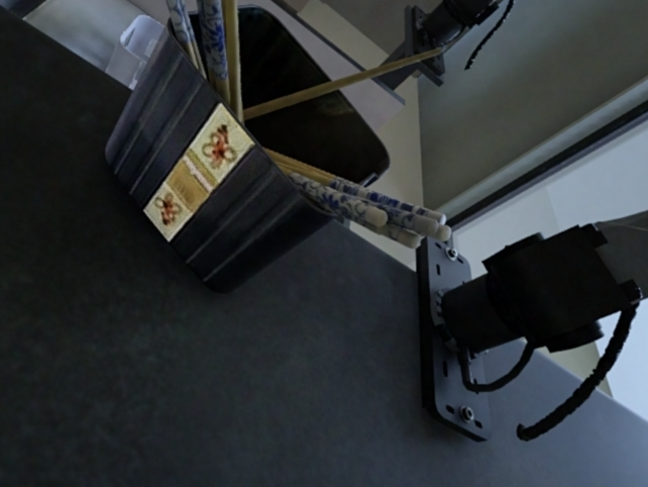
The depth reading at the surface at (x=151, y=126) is 0.276m.
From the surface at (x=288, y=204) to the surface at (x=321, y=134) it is 0.116m.
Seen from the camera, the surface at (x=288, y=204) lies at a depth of 0.254m.
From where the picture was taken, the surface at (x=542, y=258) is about 0.373m away.
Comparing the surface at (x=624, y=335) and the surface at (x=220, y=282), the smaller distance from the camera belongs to the surface at (x=220, y=282).
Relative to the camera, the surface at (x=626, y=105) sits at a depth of 1.734m.
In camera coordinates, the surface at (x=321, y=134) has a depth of 0.351m.
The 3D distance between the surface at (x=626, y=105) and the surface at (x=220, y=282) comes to 1.886m.
